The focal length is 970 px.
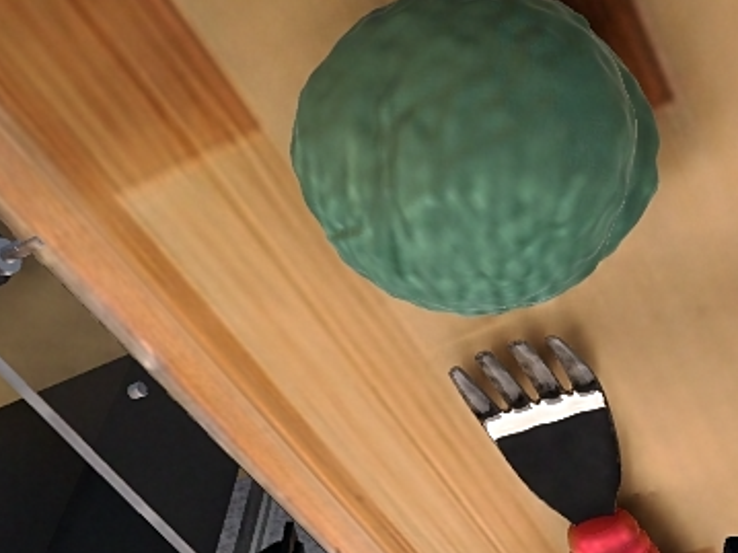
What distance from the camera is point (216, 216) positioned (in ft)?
0.563

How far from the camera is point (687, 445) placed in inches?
7.60

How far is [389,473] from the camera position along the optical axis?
0.678 ft

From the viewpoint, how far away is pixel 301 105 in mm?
128

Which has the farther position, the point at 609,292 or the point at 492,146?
the point at 609,292

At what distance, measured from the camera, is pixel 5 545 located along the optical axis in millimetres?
755

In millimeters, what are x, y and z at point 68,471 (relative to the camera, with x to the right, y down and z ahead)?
(-234, 154, 789)

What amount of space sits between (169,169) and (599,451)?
99 millimetres

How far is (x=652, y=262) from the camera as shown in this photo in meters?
0.167

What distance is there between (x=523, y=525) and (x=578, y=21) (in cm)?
12.8

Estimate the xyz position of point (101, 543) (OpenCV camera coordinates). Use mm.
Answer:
(-201, 204, 760)

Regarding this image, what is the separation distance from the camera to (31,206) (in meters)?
0.174

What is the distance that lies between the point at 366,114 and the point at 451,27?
0.015 metres

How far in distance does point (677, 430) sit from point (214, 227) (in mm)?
99

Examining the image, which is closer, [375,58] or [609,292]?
[375,58]

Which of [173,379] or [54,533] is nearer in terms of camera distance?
[173,379]

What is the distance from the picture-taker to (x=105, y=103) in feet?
0.527

